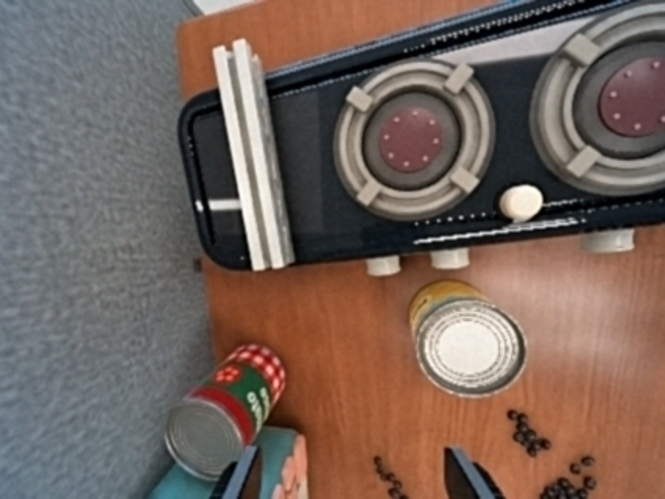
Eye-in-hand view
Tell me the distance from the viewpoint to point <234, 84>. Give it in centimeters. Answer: 14.8 centimeters.
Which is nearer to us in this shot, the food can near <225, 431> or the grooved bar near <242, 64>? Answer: The grooved bar.
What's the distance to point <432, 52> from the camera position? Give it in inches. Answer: 5.6 inches.
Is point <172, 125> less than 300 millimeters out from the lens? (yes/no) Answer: Yes.
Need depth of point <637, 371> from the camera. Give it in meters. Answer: 0.192 meters.
